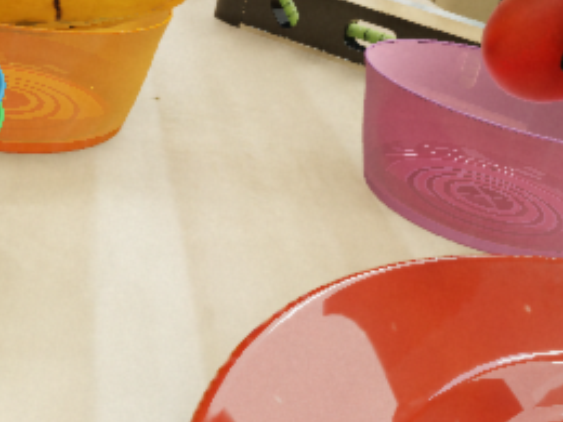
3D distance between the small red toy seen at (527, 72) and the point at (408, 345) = 144 millimetres.
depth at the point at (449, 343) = 222 millimetres.
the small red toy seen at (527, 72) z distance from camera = 322 millimetres.
